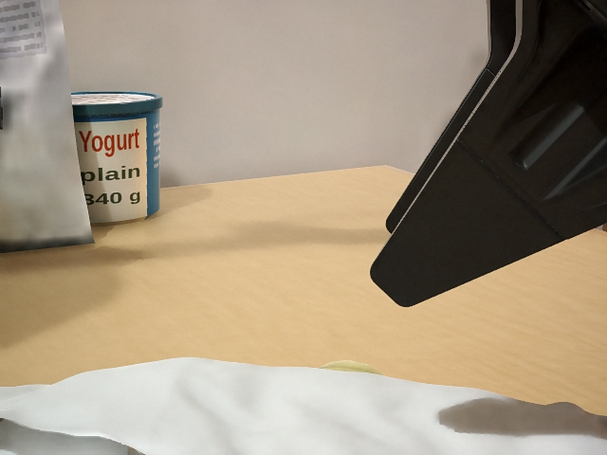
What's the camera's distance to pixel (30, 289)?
65.5 cm
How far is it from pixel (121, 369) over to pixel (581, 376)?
28.0 cm
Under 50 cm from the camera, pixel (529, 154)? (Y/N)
Y
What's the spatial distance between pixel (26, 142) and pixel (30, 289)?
11.3 cm
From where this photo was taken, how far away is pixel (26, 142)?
73.0 cm
